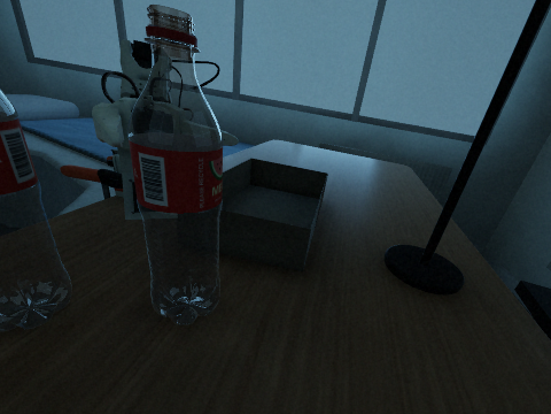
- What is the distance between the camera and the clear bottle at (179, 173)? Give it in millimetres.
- Roughly 177 mm
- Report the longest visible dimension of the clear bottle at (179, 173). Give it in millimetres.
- Roughly 227 mm
